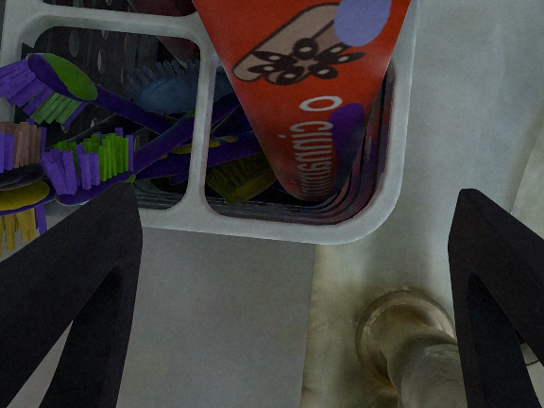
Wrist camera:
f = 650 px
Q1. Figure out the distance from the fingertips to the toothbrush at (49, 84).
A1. I'd put it at 9.7cm.

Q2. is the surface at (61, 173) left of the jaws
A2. yes

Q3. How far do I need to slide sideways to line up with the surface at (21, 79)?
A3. From here, 7.5cm left.

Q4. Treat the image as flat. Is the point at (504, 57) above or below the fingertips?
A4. In the image, the point at (504, 57) is above the fingertips.

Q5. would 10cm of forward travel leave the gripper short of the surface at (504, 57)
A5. yes

